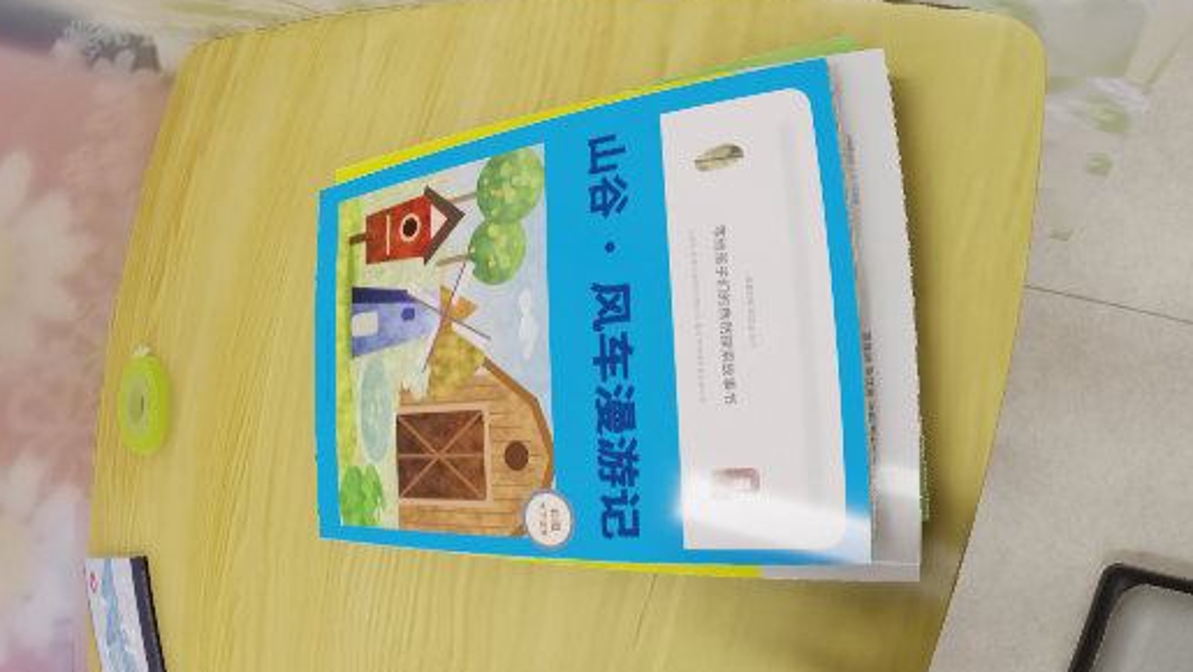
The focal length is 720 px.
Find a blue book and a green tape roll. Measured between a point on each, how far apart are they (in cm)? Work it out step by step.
Blue book: pixel (496, 344), depth: about 24.7 cm
Green tape roll: pixel (137, 439), depth: about 41.5 cm
Difference in the image plane: about 30.9 cm
Depth difference = 41.5 - 24.7 = 16.8 cm
Distance = sqrt(difference in the image plane^2 + depth difference^2) = sqrt(30.9^2 + 16.8^2) = 35.2 cm
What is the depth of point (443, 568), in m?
0.30
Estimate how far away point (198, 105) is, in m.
0.44
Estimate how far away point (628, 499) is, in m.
0.22
